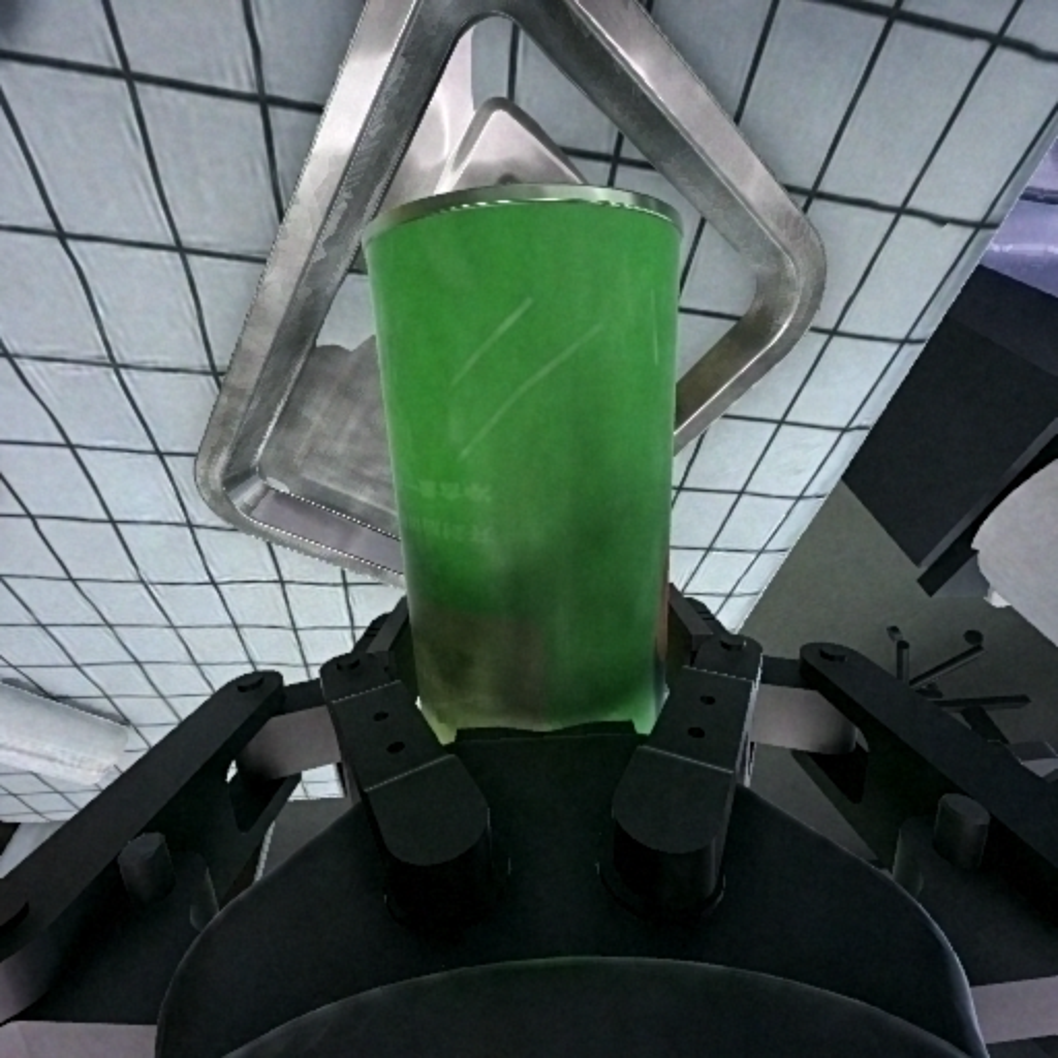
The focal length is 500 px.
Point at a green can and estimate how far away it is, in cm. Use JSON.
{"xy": [567, 484], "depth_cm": 9.1}
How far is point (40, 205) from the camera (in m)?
0.167
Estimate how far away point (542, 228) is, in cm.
7.9
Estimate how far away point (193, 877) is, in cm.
6.9
